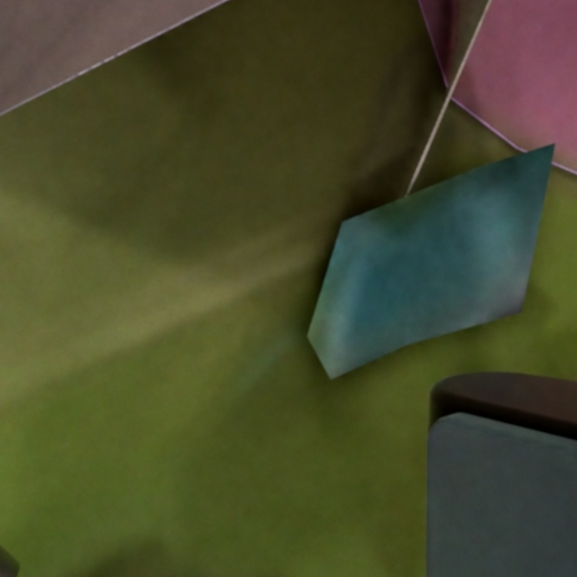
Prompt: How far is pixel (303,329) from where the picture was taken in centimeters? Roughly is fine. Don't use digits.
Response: Seventeen centimetres

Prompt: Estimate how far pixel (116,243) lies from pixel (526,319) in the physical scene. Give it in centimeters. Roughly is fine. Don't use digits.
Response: Eight centimetres

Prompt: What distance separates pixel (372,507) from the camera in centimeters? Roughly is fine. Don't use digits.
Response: Seventeen centimetres

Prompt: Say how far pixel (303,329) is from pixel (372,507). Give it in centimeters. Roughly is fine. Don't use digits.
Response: Four centimetres

